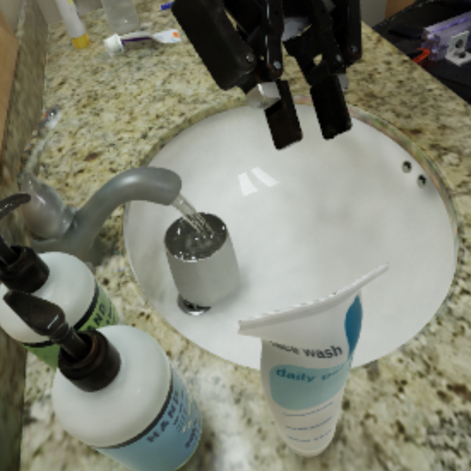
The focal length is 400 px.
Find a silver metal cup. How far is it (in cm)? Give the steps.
Pixel: (194, 273)
Opposite edges: (169, 268), (234, 252)
Apparent size = √((234 - 169)² + (268 - 252)²) = 67 px
Actual size ≈ 8.2 cm
Depth = focal length × actual size / apparent size = 400 × 8.2 / 67 = 49.0 cm
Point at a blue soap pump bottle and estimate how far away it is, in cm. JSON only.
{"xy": [149, 406], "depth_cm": 20.7}
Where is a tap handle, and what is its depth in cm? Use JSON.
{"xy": [48, 218], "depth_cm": 37.3}
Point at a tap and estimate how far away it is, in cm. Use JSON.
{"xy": [93, 211], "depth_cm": 39.1}
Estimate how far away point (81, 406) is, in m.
0.203
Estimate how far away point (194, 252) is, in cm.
45.8
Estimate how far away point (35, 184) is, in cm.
36.4
